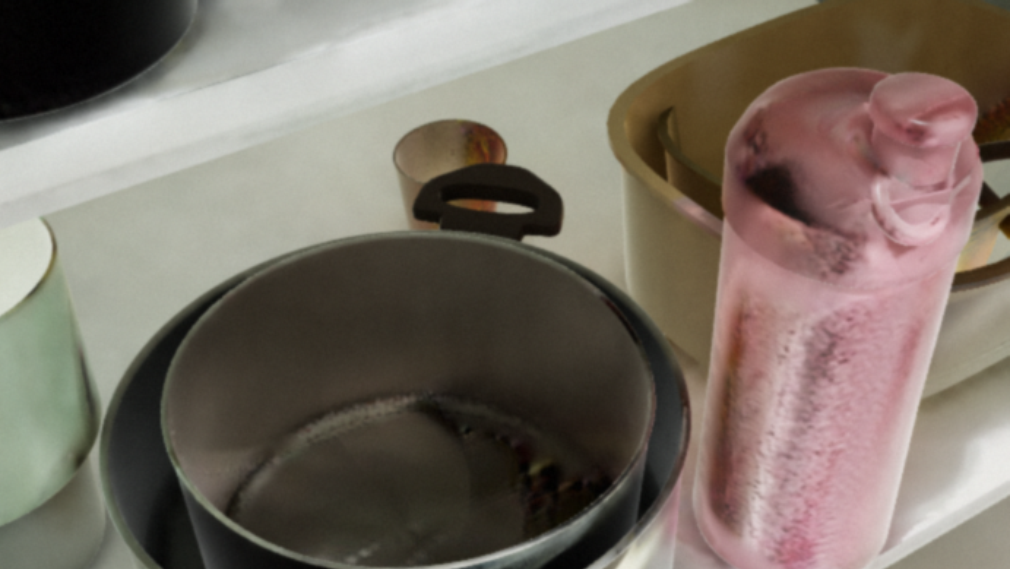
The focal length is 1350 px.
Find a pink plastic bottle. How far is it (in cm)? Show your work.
Pixel: (795, 464)
Edges: (706, 393), (913, 424)
Apparent span = √((913 − 706)² + (424 − 393)²) = 209 px
Physical span ≈ 8.5 cm
Depth = focal length × physical span ÷ apparent span = 1350 × 8.5 ÷ 209 = 54.9 cm
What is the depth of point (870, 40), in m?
0.81
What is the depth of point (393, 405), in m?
0.69
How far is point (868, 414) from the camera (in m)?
0.53
